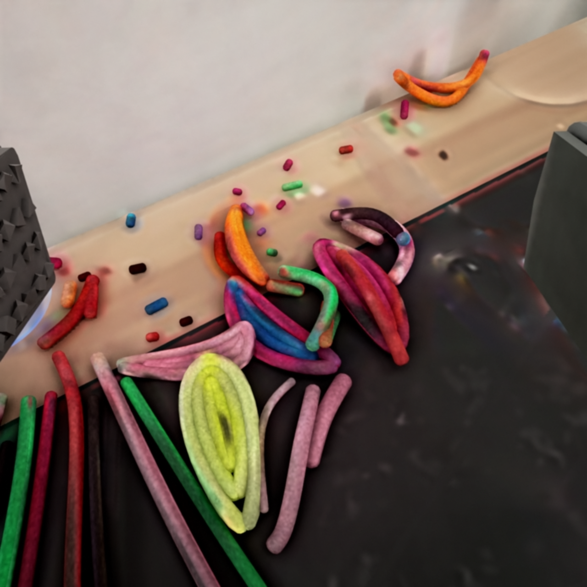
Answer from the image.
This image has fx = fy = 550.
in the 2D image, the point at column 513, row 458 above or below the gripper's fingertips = below
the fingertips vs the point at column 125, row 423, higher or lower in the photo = higher
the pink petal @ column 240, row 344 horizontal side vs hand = left
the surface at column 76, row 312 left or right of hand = left
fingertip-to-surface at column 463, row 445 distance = 0.15 metres
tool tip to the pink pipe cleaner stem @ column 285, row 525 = 0.13 metres
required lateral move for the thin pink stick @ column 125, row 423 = left
